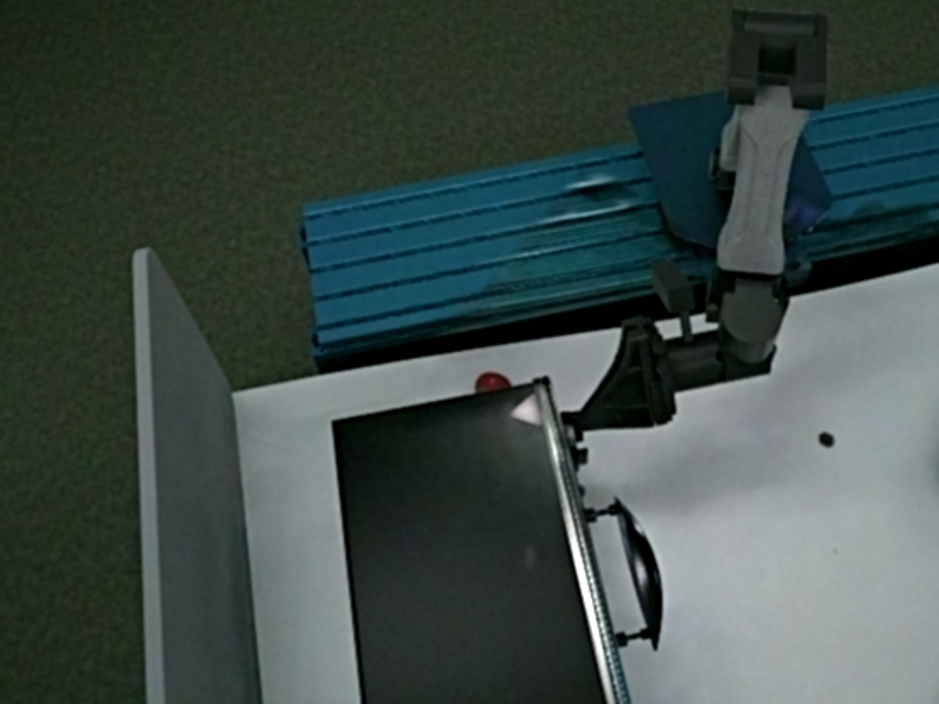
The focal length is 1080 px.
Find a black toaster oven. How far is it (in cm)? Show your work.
Location: (459, 486)
Opposite edges: (345, 565), (644, 533)
Apparent size = √((644 − 345)² + (565 − 533)²) = 301 px
Real size ≈ 27.6 cm
Distance = focal length × real size ÷ apparent size = 1080 × 27.6 ÷ 301 = 99.0 cm
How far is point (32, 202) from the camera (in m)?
2.269
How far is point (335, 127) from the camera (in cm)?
235.9
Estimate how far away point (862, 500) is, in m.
1.220
